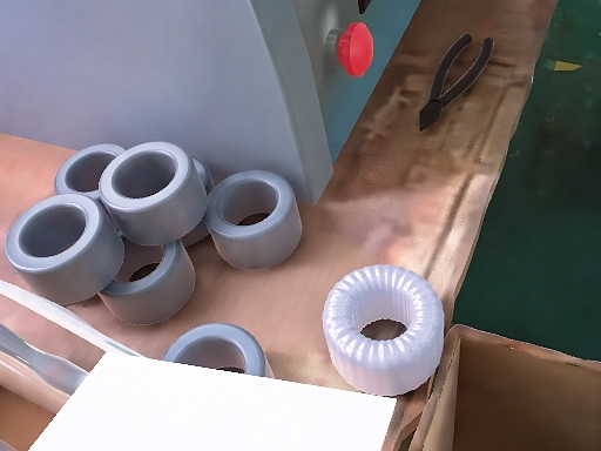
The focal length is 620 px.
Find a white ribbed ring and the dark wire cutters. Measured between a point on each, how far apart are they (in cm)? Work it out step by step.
White ribbed ring: pixel (412, 302), depth ≈ 33.3 cm
Dark wire cutters: pixel (483, 59), depth ≈ 50.0 cm
Difference across the image ≈ 19.5 cm
Depth difference = 50.0 − 33.3 = 16.7 cm
Distance = √(difference across the image² + depth difference²) = √(19.5² + 16.7²) = 25.7 cm
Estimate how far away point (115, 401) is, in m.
0.161
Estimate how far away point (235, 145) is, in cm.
42.5
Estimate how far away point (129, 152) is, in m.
0.399
